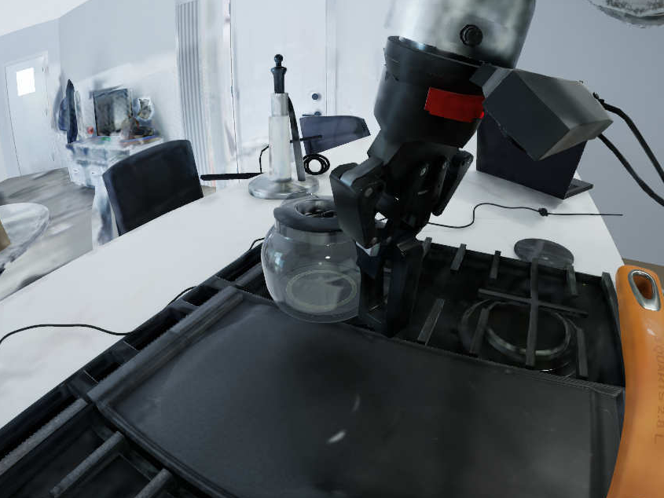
Q1. what depth is the cast iron grate near (158, 487) at
Give it in meters. No need to be exact. Number only.
A1. 0.23

Q2. For this photo, is the spot at (599, 287) or the spot at (311, 470) closer to the camera?
A2. spot at (311, 470)

Q3. Measure the straight-line distance from the spot at (139, 187) to the cast iron grate near (158, 487). Give it in meters. No need to be exact. Number only.
A3. 1.01

